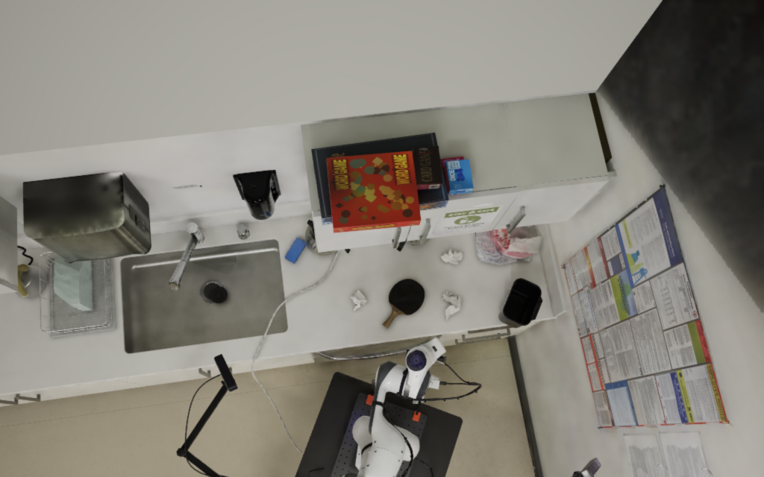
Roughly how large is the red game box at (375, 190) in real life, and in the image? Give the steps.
Actual size ≈ 26.9 cm
Edge pixels: (329, 195), (416, 187)
Size in the image = sqrt((416 - 329)^2 + (195 - 187)^2) = 87 px
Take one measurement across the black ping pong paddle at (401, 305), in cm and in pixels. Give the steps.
Actual size ≈ 13.3 cm
Edge pixels: (389, 293), (410, 314)
Size in the image = sqrt((410 - 389)^2 + (314 - 293)^2) = 30 px
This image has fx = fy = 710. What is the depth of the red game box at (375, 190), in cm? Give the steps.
Distance = focal length * actual size / size in the image = 710 * 26.9 / 87 = 219.5 cm
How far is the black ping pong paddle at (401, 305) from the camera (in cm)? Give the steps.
Distance = focal length * actual size / size in the image = 710 * 13.3 / 30 = 314.8 cm
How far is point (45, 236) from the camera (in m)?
2.437
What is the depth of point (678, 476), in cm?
222.3
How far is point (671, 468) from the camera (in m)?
2.267
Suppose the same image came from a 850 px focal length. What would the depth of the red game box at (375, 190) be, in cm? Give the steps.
Distance = focal length * actual size / size in the image = 850 * 26.9 / 87 = 262.8 cm
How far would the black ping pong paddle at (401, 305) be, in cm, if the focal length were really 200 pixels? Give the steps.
Distance = focal length * actual size / size in the image = 200 * 13.3 / 30 = 88.7 cm
